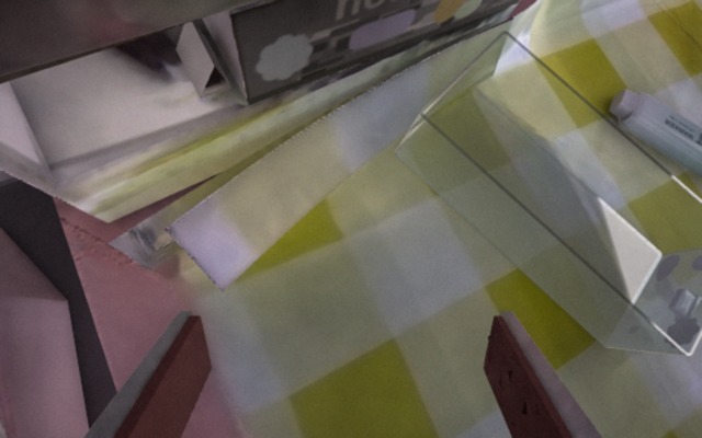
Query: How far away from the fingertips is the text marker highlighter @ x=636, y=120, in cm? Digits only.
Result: 22.8
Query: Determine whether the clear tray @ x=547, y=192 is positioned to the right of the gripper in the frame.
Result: yes
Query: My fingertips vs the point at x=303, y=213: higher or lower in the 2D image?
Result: lower
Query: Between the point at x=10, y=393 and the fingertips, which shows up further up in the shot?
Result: the fingertips
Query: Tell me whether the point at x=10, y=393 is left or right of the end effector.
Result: left
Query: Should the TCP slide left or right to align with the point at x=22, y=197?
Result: left
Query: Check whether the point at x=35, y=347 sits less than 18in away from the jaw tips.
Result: yes
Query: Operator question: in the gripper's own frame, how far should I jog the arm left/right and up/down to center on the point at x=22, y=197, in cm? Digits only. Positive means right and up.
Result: -25.8, -2.3
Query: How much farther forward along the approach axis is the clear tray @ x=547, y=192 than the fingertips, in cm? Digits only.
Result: 11.1
